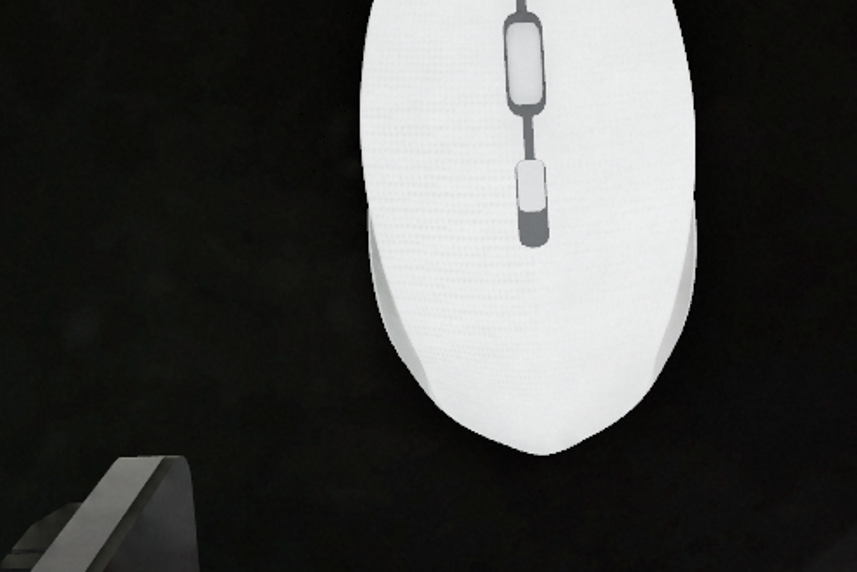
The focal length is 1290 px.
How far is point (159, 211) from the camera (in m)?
0.253
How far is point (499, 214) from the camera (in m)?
0.224
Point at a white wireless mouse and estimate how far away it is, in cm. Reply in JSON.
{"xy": [508, 246], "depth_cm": 22.4}
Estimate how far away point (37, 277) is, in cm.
25.6
